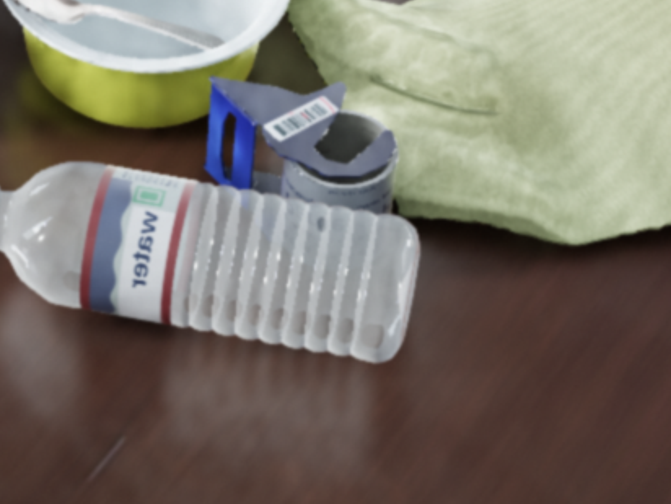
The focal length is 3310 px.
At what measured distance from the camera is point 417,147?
149.8 cm

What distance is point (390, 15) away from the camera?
152.8 cm

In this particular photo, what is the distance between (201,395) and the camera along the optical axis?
4.659ft

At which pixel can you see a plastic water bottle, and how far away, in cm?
[222, 287], 140.4 cm

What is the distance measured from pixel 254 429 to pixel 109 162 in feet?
0.56

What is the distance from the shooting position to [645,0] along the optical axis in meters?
1.53

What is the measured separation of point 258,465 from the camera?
139.5 centimetres

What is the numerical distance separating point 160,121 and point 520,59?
167 mm

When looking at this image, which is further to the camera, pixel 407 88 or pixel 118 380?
pixel 407 88

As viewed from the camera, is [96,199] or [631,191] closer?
[96,199]

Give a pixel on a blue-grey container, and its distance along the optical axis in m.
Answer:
(336, 155), 1.488 m

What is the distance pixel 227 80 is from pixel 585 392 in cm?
21.1

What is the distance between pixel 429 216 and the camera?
149.2cm

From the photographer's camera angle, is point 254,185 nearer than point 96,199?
No

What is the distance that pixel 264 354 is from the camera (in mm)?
1439

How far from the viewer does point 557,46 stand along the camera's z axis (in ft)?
4.97

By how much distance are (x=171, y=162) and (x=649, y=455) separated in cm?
26.5

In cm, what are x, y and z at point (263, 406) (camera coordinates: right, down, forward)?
(-3.1, 6.6, 141.8)

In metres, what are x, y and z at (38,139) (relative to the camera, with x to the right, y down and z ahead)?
(-0.137, -0.052, 1.520)
